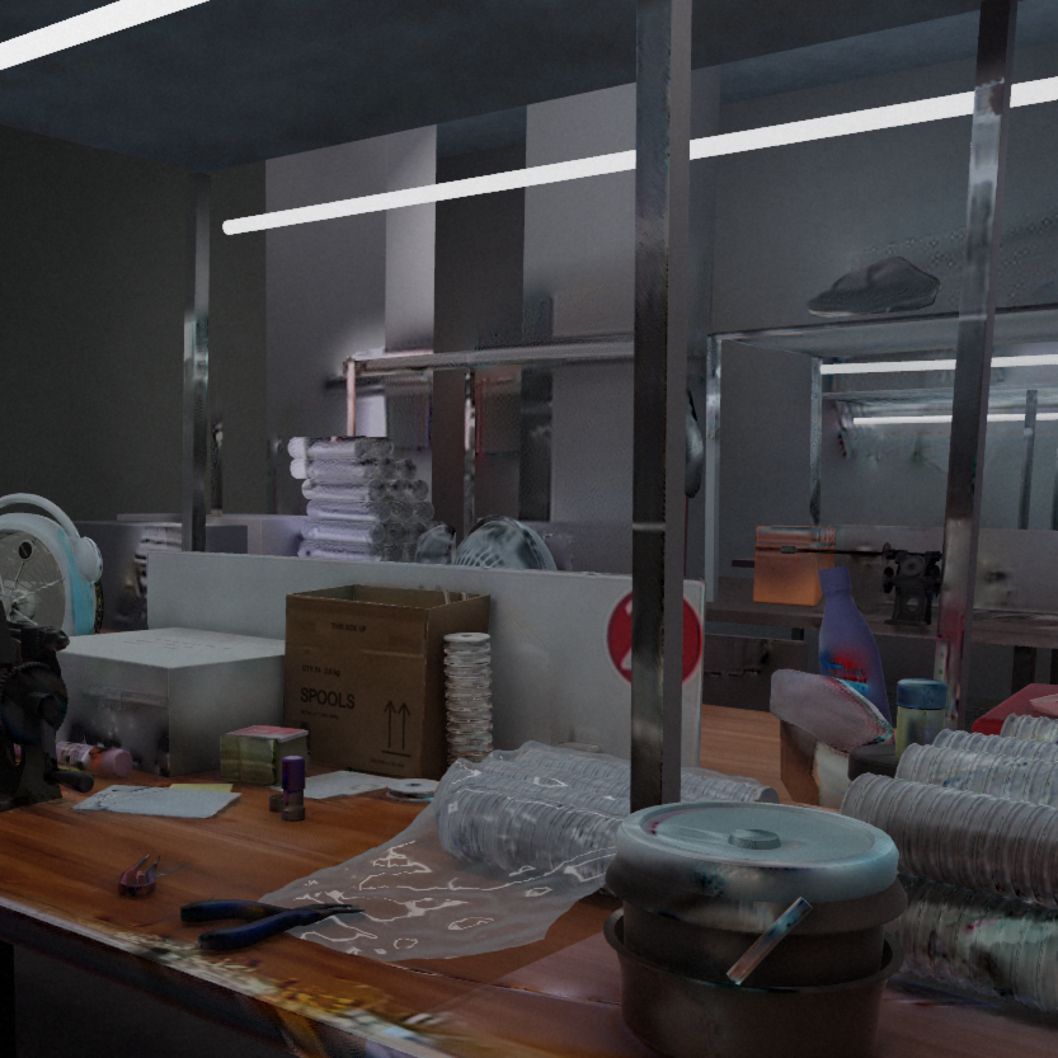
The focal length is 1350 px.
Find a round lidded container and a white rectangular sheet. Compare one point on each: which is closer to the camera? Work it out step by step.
Round lidded container: pixel (843, 958), depth ≈ 67.4 cm
White rectangular sheet: pixel (196, 802), depth ≈ 123.9 cm
Compare the depths: 67.4 < 123.9
Closer: round lidded container
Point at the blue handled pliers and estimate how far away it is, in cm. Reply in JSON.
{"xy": [261, 926], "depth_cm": 87.2}
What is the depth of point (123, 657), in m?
1.416
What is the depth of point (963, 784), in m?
0.848
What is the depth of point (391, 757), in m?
1.359
